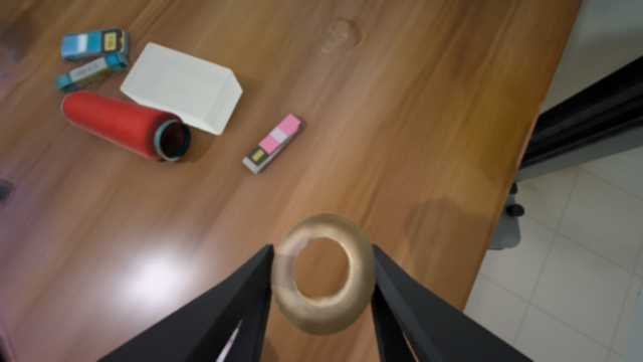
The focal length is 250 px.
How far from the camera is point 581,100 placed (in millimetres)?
439

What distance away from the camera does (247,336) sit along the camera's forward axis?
0.291 ft

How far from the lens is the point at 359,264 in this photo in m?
0.098

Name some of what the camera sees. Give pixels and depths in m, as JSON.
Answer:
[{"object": "small tape roll", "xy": [333, 316], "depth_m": 0.094}, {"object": "slim container", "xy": [110, 67], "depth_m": 0.289}, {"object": "red cylinder", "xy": [123, 122], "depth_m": 0.232}, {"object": "white box", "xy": [166, 86], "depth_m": 0.251}]

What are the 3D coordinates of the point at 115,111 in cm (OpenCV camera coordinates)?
(-19.5, -6.6, 23.6)

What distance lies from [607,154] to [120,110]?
77.8 centimetres

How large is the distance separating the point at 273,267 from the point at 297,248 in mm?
12

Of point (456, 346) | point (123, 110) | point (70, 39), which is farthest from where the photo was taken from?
point (70, 39)

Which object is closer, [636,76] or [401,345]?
[401,345]

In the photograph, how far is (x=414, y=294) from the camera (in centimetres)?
6.8

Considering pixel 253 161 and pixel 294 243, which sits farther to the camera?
pixel 253 161

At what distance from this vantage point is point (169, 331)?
0.053 metres

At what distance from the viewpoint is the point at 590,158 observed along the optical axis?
1.657ft

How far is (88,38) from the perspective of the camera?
0.296m

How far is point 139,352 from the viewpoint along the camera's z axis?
48 millimetres

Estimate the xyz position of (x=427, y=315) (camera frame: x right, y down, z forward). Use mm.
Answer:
(25, 32, 59)

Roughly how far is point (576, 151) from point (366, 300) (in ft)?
1.971

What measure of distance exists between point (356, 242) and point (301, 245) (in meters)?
0.022
